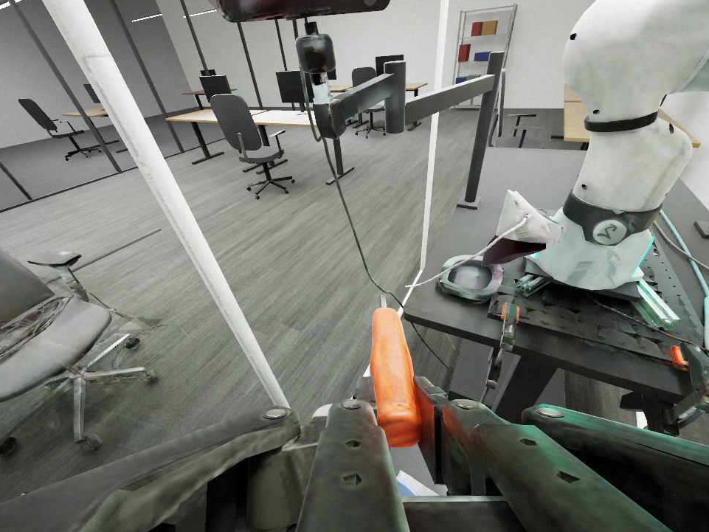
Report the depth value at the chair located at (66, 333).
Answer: Around 1.239 metres
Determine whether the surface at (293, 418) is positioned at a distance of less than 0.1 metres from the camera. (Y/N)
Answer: Y
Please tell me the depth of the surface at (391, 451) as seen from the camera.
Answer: Around 0.342 metres
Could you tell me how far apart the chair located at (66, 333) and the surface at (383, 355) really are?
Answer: Around 1.719 metres
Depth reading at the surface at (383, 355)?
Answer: Around 0.117 metres
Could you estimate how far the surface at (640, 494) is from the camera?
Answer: Around 0.052 metres
